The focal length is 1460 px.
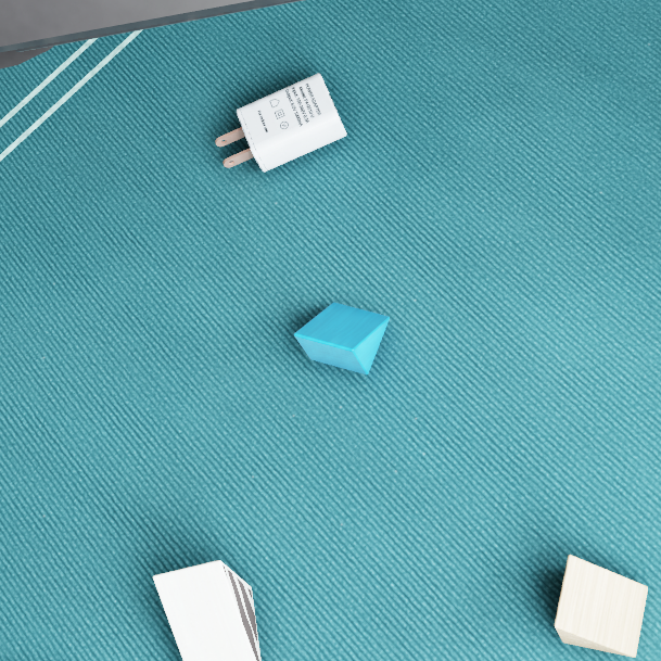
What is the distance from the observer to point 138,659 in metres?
0.60

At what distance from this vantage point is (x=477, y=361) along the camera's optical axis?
2.011ft

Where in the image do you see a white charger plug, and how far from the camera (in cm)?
(279,122), 66.4 cm

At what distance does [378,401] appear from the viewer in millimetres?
617

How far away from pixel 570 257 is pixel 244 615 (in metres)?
0.20

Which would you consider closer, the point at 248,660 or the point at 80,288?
the point at 248,660

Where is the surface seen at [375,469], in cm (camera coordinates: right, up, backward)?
(1.8, -5.7, -60.5)

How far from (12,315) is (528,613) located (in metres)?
0.28

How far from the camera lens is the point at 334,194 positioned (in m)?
0.66

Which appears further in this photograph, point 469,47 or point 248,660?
point 469,47

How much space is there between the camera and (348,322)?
622mm

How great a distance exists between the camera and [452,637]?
0.57 metres

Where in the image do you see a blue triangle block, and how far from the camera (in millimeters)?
(323, 335), 609 millimeters

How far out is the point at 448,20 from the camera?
68.7 centimetres

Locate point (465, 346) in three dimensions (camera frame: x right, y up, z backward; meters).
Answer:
(0.057, -0.007, -0.617)

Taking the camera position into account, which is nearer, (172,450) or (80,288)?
(172,450)

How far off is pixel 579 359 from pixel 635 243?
0.06 meters

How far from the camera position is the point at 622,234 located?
62.0cm

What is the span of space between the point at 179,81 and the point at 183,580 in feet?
0.86
